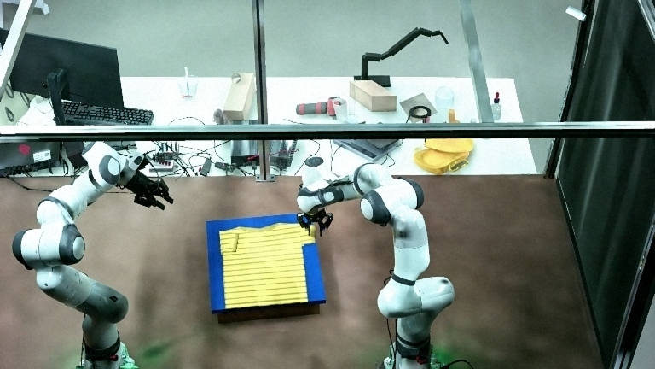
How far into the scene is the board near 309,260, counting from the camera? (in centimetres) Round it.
387 cm or so.
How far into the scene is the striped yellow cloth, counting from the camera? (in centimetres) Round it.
391 cm or so.
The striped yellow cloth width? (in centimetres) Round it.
Something like 30 cm.
